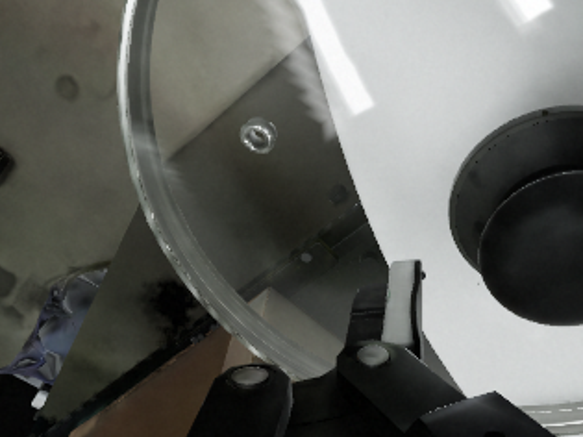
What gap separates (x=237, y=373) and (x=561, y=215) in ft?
0.30

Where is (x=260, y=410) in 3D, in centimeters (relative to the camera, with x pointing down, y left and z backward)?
(2.7, 0.4, -10.5)

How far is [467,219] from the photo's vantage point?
0.20 metres

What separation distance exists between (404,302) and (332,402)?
2.8 cm

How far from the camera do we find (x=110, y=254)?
1.21m

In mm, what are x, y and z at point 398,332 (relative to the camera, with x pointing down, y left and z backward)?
(19, -18, -124)

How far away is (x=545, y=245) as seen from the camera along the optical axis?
0.555 feet

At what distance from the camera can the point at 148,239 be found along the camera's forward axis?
0.88 m

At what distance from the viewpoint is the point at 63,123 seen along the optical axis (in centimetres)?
107.8

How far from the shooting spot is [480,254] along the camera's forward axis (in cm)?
18.2

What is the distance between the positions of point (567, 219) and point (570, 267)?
0.042ft

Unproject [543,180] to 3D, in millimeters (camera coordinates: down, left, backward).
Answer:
(-9, -58, -170)

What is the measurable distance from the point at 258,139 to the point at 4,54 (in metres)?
0.91

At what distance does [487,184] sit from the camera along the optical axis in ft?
0.61

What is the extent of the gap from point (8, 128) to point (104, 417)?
1.894ft

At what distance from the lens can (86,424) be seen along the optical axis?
0.67m

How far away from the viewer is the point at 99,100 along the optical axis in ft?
3.44
